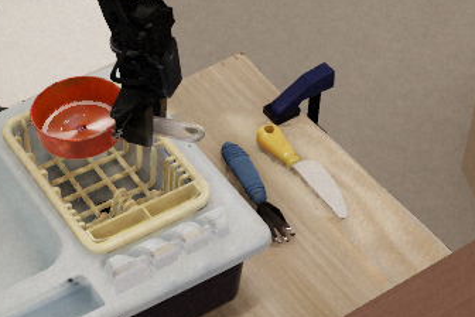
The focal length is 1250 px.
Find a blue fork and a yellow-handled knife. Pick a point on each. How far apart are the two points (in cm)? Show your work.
Blue fork: pixel (238, 162), depth ~ 125.0 cm
Yellow-handled knife: pixel (270, 136), depth ~ 128.0 cm
Gap across the image ~ 4.2 cm
Depth gap = 128.0 - 125.0 = 3.0 cm
Total distance = sqrt(gap across the image**2 + depth gap**2) = sqrt(4.2**2 + 3.0**2) = 5.2 cm
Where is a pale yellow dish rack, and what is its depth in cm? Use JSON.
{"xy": [170, 208], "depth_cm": 110.8}
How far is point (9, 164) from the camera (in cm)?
116.5
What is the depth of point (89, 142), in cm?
112.4
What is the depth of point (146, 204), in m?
1.11
